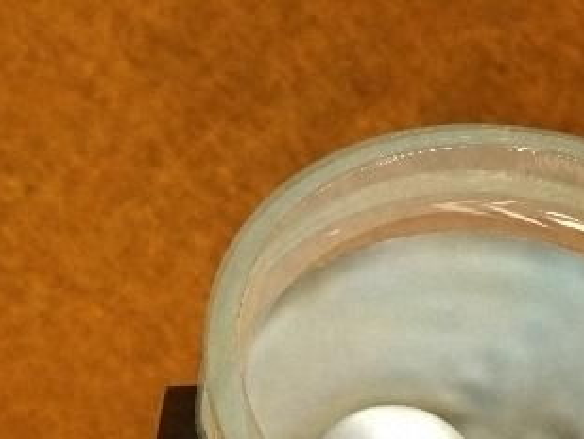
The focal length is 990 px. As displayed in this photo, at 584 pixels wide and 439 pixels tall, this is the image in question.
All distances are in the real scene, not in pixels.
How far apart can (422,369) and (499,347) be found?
0.017 metres

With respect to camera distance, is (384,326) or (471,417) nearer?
(384,326)

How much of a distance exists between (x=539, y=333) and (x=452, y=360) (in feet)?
0.067

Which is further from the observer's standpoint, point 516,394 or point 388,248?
point 516,394

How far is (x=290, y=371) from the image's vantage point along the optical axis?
185 mm

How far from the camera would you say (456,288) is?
0.187 meters

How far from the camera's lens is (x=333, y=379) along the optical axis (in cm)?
19.8

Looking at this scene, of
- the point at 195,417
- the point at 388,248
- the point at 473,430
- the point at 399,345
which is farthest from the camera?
the point at 473,430

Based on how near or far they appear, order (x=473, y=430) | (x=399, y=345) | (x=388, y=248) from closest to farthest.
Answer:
(x=388, y=248), (x=399, y=345), (x=473, y=430)

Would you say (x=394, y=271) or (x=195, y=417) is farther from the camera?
(x=394, y=271)

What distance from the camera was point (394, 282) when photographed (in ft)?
0.603

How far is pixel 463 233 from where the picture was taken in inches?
6.93

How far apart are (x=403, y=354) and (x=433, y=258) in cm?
2.9

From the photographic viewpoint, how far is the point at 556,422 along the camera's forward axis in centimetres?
20.5

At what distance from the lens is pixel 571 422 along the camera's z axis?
20.2 cm

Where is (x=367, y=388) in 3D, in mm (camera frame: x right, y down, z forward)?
(16, 35, 207)

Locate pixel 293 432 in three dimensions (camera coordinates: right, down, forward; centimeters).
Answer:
(0.0, 4.3, 20.1)

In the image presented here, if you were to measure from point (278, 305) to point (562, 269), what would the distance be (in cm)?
5.1

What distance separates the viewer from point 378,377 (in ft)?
0.672

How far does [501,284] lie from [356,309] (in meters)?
0.027

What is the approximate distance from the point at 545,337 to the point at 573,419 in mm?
22

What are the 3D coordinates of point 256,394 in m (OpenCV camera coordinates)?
(-0.006, 0.031, 0.177)

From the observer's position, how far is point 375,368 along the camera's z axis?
0.663ft
